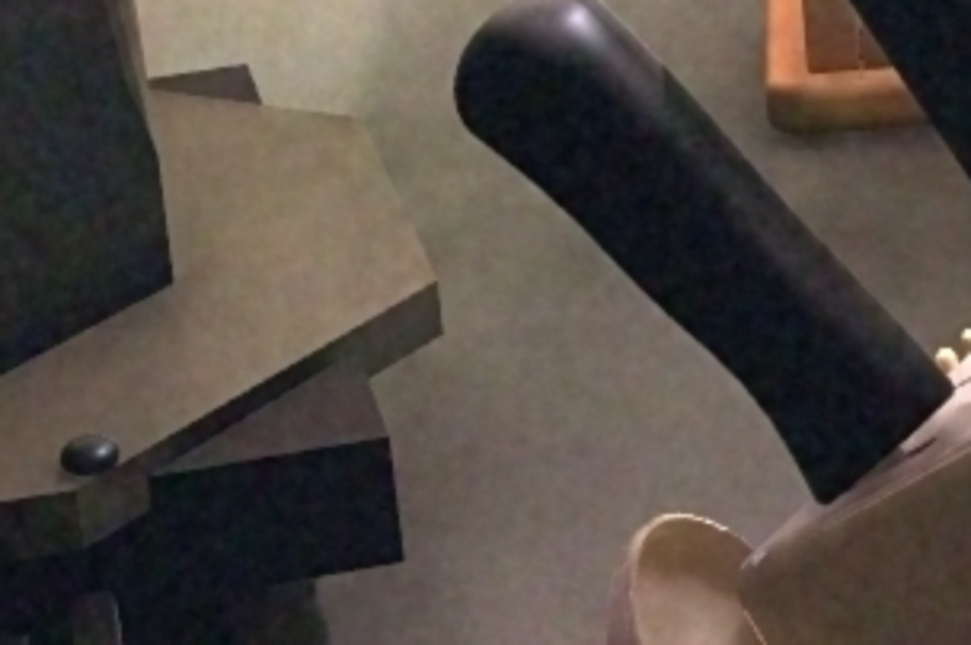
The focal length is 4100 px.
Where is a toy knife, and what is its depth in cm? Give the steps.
Pixel: (851, 410)
Edge pixels: (643, 290), (763, 177)
Size in the image = √((763 − 643)² + (290 − 177)²) = 165 px
True size ≈ 1.5 cm
Depth = focal length × true size / size in the image = 4100 × 1.5 / 165 = 37.3 cm
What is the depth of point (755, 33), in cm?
86.0
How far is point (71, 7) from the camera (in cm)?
61.3
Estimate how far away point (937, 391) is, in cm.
36.7
